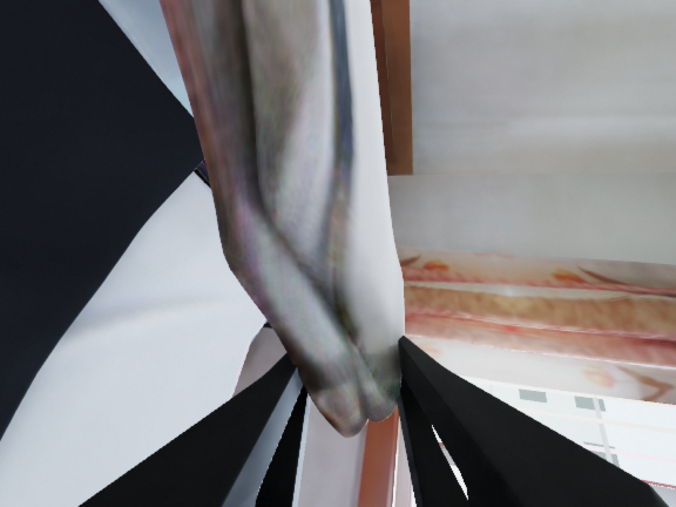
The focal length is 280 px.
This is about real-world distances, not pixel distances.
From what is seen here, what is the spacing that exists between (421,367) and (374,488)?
1.043 meters

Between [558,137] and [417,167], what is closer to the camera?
[558,137]

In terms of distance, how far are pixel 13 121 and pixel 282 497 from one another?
16.6 centimetres

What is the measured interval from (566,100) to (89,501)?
4.975 ft

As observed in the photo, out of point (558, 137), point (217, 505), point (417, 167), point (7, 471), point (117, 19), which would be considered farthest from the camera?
point (417, 167)

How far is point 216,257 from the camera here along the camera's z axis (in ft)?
0.781

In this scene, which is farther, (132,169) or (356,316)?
(132,169)

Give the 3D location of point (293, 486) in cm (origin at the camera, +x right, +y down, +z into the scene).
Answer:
(-1.1, 6.2, 7.7)

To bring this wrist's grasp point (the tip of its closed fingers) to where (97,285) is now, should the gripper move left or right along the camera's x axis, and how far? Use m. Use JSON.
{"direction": "left", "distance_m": 0.127}

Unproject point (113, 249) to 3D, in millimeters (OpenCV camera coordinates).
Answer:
(-117, -2, 163)

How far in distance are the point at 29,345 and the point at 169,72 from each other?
300mm

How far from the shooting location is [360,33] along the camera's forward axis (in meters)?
0.048

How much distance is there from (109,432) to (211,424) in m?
0.186

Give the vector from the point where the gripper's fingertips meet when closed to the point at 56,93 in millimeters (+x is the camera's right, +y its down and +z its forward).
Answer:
(-122, -103, 22)

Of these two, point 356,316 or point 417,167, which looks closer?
point 356,316

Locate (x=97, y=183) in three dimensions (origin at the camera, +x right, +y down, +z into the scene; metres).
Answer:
(-0.116, -0.034, 0.152)

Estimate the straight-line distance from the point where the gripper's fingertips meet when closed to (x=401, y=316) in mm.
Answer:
23

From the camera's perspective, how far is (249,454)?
45 mm

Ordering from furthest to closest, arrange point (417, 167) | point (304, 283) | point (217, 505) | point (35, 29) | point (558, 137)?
point (417, 167) → point (558, 137) → point (35, 29) → point (304, 283) → point (217, 505)

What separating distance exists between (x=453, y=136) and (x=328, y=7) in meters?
1.469

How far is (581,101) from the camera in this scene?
1029 millimetres

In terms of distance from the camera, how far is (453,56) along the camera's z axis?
1.021 metres

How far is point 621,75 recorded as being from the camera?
929mm

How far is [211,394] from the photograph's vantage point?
0.263 meters

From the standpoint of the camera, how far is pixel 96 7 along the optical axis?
0.134 m

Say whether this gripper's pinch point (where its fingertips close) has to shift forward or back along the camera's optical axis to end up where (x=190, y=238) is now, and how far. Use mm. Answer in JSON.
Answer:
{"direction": "forward", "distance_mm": 104}

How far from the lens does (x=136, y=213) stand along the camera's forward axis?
0.171 meters
